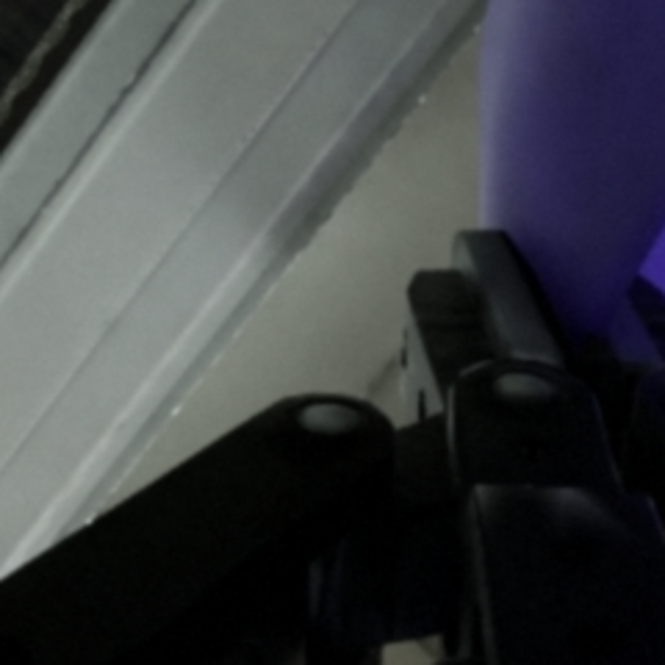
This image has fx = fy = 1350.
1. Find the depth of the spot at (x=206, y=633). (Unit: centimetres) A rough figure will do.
About 10 cm.
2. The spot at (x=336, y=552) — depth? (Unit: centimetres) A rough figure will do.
About 11 cm.
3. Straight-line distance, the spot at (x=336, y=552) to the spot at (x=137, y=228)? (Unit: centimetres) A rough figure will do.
About 17 cm.
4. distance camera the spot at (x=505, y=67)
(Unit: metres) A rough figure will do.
About 0.17 m.
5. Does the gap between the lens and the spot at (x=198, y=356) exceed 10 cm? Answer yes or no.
Yes.
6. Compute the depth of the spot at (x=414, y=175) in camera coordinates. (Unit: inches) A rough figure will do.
About 17 in.
